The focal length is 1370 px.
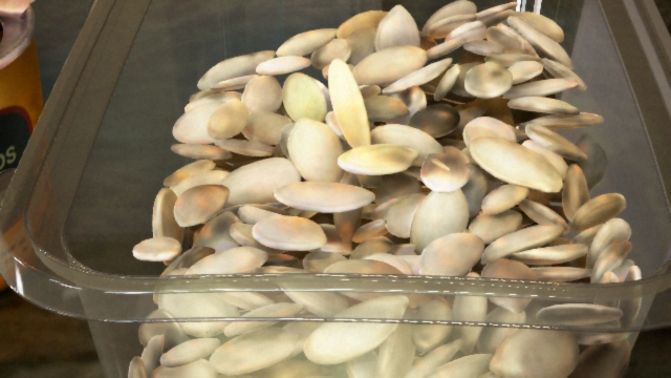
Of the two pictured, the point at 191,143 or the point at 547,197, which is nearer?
the point at 547,197

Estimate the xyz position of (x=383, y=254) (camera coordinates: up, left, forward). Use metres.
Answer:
(-0.014, -0.010, 0.292)

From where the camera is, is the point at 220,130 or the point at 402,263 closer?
the point at 402,263

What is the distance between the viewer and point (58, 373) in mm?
327

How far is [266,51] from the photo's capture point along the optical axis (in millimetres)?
388

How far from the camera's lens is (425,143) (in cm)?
32.0

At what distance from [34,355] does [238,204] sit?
6.1cm

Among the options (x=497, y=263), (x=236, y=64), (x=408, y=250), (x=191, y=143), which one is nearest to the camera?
(x=497, y=263)

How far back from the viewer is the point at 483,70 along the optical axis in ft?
1.124

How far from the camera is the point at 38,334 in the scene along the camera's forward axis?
0.340m

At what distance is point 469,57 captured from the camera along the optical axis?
383 millimetres

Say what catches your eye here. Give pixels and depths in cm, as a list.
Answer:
- pumpkin seed (199, 208): 29.9 cm

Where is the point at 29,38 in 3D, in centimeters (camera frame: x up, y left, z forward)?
(3.7, 7.6, 34.2)

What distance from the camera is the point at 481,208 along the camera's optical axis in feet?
1.005

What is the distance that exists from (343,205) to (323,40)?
0.290ft

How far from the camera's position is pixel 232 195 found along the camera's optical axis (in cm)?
33.5

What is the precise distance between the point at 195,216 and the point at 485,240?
0.063 meters

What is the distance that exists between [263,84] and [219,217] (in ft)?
0.194
